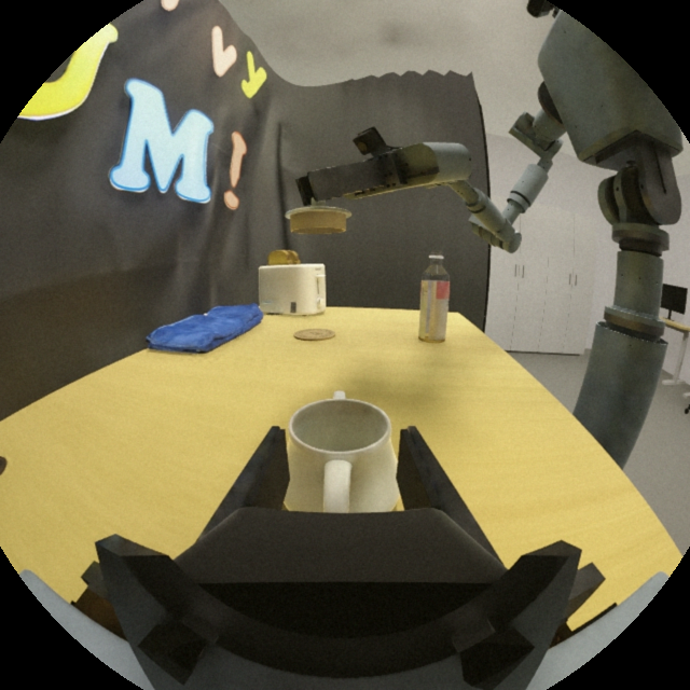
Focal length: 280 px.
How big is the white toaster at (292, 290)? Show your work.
Real span ≈ 23.2 cm
Opposite edges: (258, 290), (325, 290)
Span in pixels = 325 − 258 = 67 px
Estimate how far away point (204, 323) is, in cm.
62.5
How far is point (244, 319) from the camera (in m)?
0.678
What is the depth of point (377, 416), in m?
0.179
